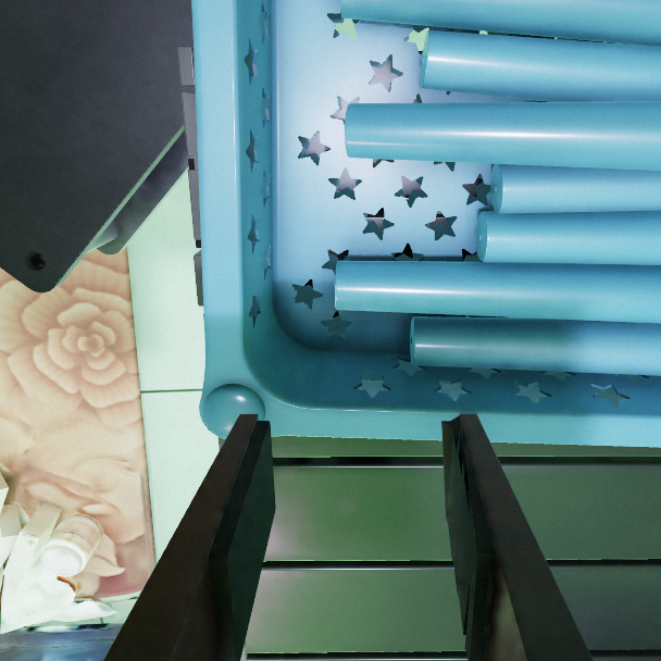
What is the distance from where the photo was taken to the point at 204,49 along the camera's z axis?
0.124 meters

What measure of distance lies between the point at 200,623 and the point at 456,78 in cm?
14.4

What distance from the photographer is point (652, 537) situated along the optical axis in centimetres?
25.3

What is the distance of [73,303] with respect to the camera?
74.3 cm

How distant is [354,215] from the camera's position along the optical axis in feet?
0.572

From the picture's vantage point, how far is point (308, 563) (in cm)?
27.5

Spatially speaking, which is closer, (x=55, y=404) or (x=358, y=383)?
(x=358, y=383)

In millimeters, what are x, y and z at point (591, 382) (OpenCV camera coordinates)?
(96, 17, 179)

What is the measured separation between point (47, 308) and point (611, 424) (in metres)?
0.770

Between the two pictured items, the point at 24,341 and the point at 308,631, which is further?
the point at 24,341

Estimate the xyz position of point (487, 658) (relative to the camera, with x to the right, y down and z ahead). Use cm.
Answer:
(2.8, 5.4, 9.4)

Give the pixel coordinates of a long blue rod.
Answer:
(638, 13)

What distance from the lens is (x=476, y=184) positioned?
7.32 inches

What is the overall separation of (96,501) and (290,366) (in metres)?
0.828

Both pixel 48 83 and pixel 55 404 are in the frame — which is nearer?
pixel 48 83

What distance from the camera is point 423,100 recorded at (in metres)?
0.155

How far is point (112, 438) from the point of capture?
0.836 metres

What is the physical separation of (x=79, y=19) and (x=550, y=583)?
1.094 ft
